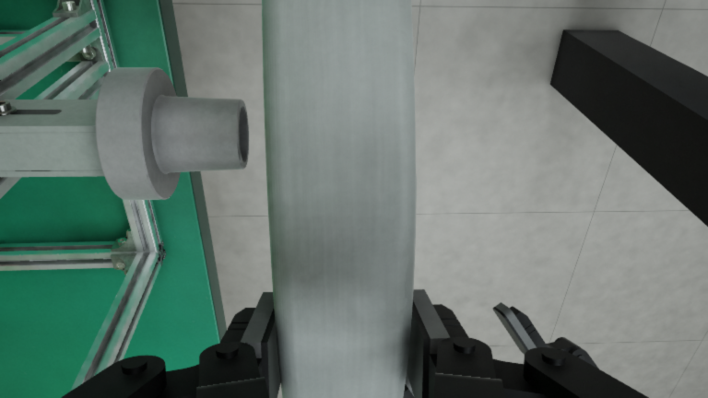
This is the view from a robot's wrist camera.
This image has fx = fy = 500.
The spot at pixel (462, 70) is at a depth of 1280 mm.
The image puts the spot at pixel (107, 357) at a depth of 386 mm.
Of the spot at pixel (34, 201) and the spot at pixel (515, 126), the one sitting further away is the spot at pixel (515, 126).
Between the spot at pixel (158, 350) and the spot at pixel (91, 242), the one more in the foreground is the spot at pixel (91, 242).
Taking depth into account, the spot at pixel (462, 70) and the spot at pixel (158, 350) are 993 mm apart.
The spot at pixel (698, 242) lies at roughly 1639 mm from the camera.
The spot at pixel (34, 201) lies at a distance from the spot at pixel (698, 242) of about 1851 mm.
